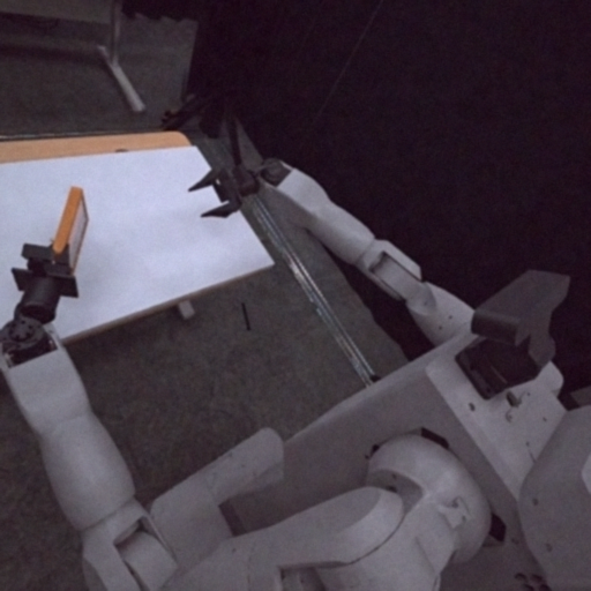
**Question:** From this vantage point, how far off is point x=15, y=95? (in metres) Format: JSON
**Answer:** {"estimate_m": 2.04}

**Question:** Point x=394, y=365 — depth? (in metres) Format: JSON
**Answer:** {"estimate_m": 2.24}

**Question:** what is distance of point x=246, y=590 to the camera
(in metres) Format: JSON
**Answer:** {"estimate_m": 0.46}

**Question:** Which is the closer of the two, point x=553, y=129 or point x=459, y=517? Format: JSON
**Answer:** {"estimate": "point x=459, y=517"}

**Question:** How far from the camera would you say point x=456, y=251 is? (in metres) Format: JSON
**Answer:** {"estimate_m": 1.80}

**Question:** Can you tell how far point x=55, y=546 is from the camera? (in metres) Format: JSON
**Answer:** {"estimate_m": 1.22}

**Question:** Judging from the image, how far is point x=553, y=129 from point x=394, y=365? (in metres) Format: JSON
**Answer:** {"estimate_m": 1.34}

